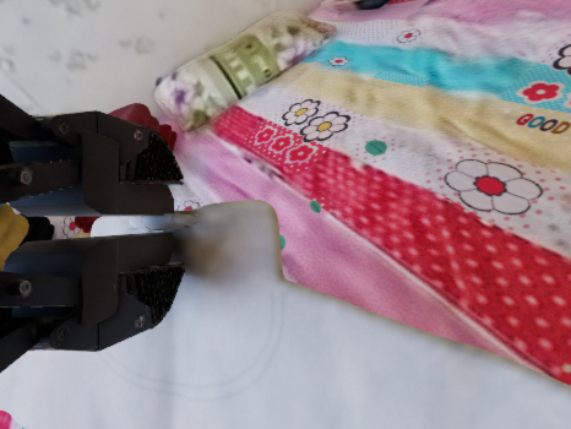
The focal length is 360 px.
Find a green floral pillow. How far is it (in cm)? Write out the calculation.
Position in the image: (257, 61)
Opposite edges: (165, 113), (312, 19)
Apparent size = √((312 − 165)² + (113 − 19)²) = 174 px
Physical size ≈ 48.5 cm
Depth = focal length × physical size / apparent size = 360 × 48.5 / 174 = 100.3 cm
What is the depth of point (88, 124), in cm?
11.8
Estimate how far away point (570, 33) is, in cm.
53.7
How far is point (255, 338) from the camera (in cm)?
15.6
